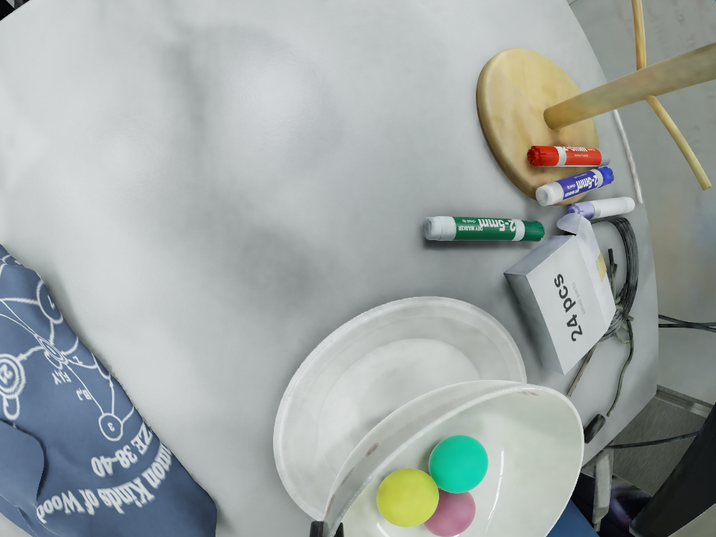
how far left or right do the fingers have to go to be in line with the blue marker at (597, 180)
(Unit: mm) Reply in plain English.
Best guess: 262 millimeters to the right.

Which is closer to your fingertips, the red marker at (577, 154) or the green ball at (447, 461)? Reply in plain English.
The green ball is nearest.

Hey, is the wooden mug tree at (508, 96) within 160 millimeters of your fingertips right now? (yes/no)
No.

